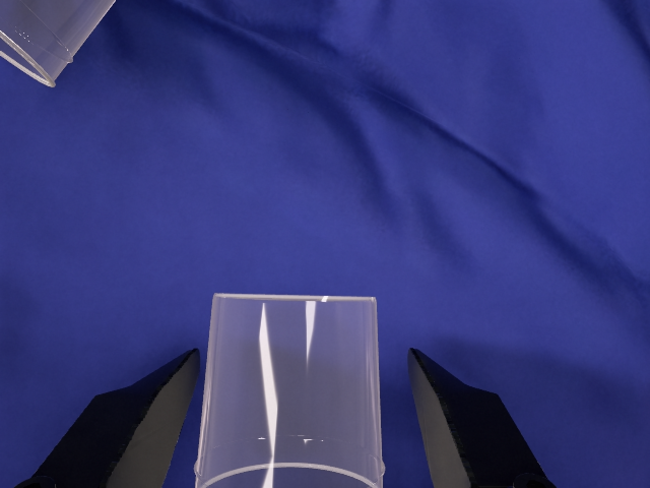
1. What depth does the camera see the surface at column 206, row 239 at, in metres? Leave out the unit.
0.154
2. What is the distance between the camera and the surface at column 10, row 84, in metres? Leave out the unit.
0.149
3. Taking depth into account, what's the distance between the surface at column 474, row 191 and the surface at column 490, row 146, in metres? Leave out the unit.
0.016
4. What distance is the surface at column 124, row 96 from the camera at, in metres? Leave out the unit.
0.153
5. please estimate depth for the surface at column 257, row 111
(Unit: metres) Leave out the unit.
0.157
